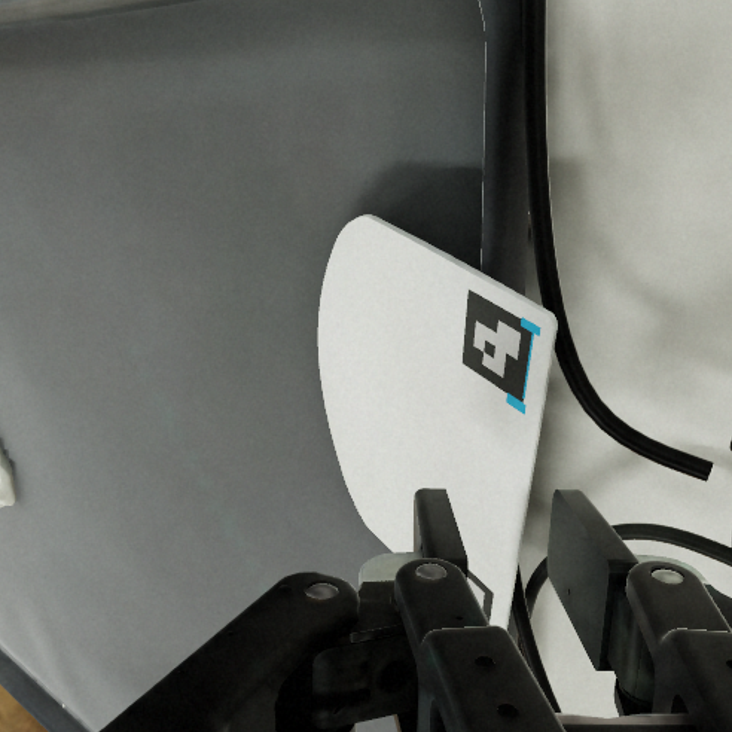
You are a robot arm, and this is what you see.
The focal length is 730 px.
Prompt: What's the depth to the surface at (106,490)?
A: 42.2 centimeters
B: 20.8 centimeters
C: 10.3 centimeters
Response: A: 42.2 centimeters

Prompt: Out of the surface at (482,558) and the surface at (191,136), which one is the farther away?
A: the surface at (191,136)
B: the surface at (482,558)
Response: A: the surface at (191,136)

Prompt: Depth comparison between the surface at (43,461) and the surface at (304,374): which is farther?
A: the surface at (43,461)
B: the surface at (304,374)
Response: A: the surface at (43,461)

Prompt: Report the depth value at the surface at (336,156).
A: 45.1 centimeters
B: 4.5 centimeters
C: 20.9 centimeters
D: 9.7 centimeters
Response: C: 20.9 centimeters

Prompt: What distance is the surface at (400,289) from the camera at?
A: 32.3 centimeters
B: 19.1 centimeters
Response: B: 19.1 centimeters

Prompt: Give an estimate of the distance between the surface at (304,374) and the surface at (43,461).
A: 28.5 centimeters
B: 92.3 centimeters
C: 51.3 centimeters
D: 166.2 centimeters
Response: A: 28.5 centimeters

